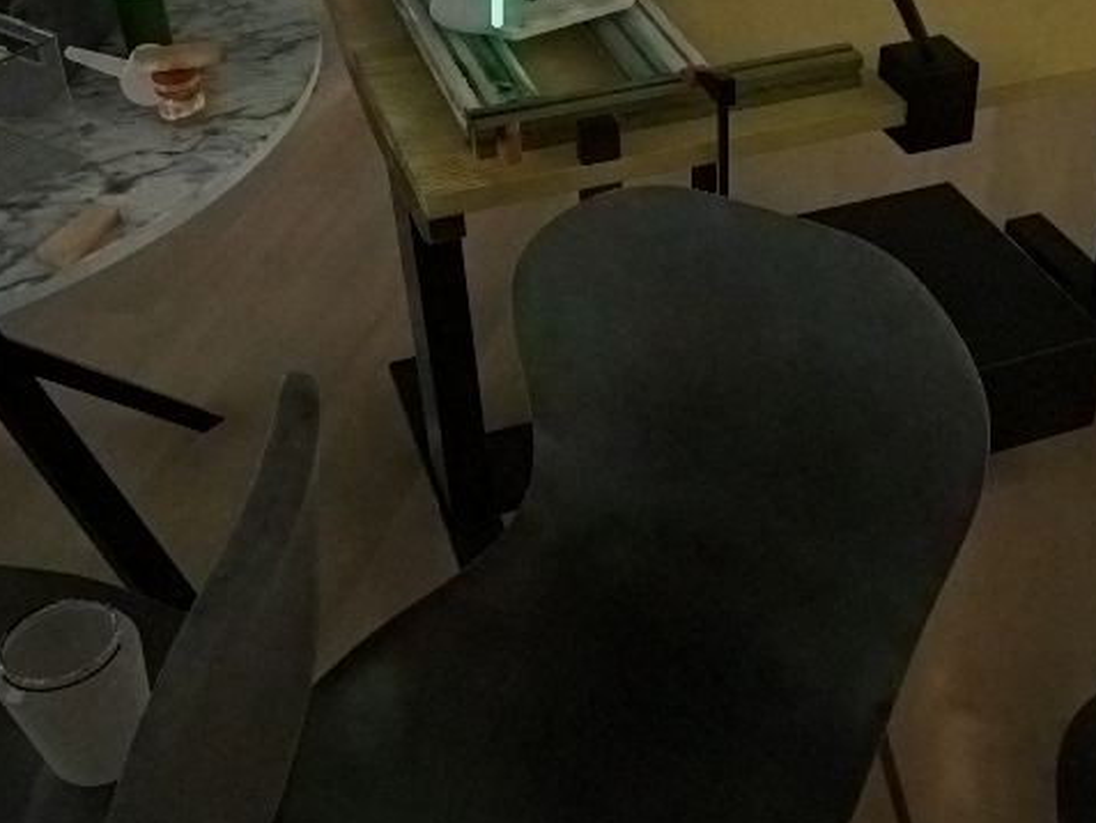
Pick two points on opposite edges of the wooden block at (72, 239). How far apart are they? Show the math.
True size ≈ 7.6 cm
Edge pixels: (46, 261), (114, 206)
Size in pixels = √((114 - 46)² + (261 - 206)²) = 87 px
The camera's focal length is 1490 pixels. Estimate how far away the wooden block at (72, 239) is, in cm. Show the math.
Depth = focal length × true size / size in pixels = 1490 × 7.6 / 87 = 130.2 cm
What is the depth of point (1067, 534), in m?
2.028
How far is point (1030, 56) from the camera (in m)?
1.622
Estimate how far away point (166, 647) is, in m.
1.286
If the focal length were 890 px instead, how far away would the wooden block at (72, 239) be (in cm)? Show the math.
Depth = focal length × true size / size in pixels = 890 × 7.6 / 87 = 77.7 cm
